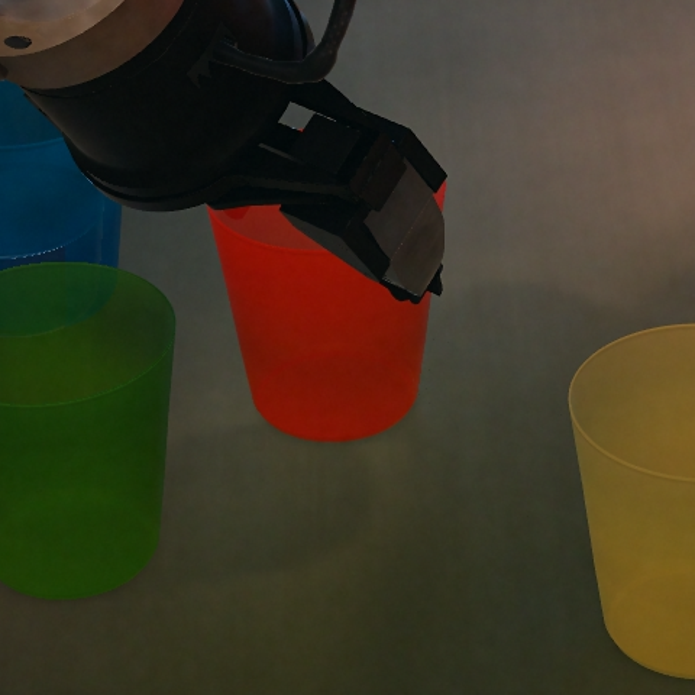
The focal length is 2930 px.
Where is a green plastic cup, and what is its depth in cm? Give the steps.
Pixel: (57, 368)
Endpoints: (46, 262), (46, 599)
Span in pixels = 599 - 262 = 337 px
Physical span ≈ 10.4 cm
Distance = focal length * physical span / span in pixels = 2930 * 10.4 / 337 = 90.4 cm
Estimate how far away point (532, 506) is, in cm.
93.2
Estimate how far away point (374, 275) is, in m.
0.861
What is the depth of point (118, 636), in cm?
88.7
